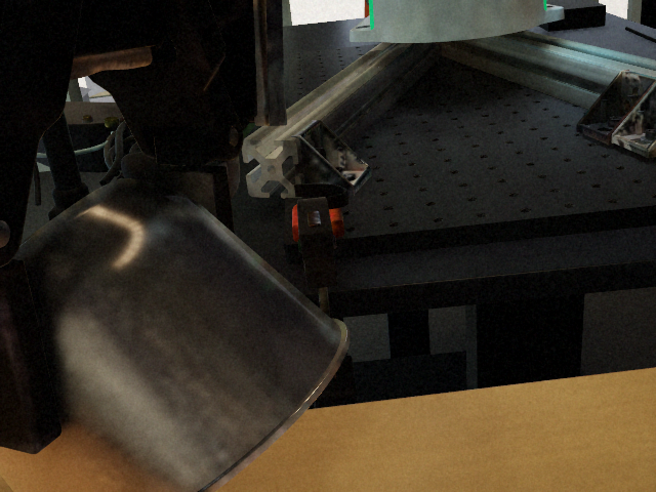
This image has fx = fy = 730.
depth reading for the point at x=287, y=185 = 0.474 meters
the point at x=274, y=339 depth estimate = 0.147 meters
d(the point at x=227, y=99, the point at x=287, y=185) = 0.289 meters
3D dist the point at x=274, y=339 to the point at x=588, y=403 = 0.172 meters
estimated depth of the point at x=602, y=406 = 0.273 meters
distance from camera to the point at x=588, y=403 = 0.275 meters
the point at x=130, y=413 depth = 0.139 meters
